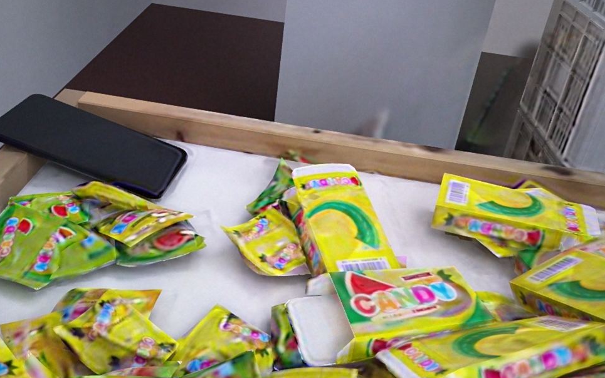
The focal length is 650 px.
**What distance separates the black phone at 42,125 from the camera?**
About 54.6 cm

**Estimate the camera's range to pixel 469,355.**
About 35.6 cm

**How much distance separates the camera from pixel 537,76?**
About 153.5 cm

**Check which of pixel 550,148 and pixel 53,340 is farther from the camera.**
Pixel 550,148

